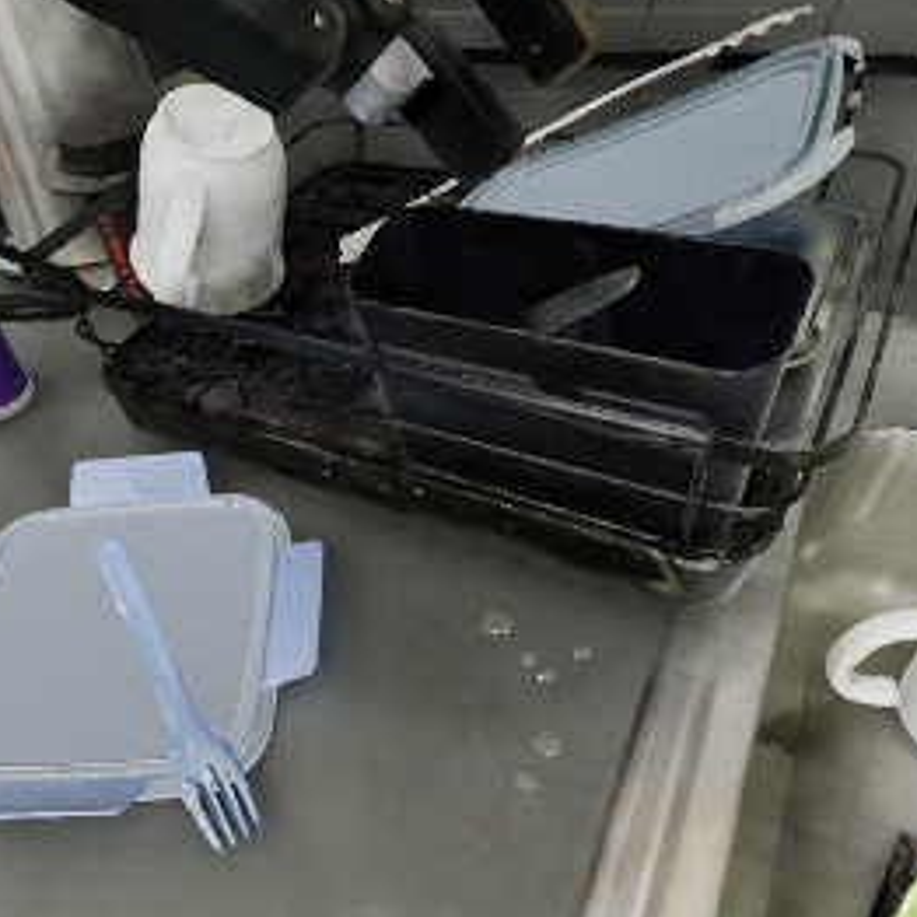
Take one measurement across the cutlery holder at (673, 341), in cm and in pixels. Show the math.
Real size ≈ 16.0 cm
Opposite edges: (360, 252), (790, 349)
Size in pixels = sqrt((790 - 360)^2 + (349 - 252)^2) = 441 px
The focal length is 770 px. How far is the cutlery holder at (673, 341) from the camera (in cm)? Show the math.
Distance = focal length * real size / size in pixels = 770 * 16.0 / 441 = 27.9 cm
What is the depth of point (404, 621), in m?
0.373
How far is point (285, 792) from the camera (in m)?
0.325
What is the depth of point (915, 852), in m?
0.388
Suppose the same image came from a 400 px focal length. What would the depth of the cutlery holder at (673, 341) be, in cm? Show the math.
Distance = focal length * real size / size in pixels = 400 * 16.0 / 441 = 14.5 cm
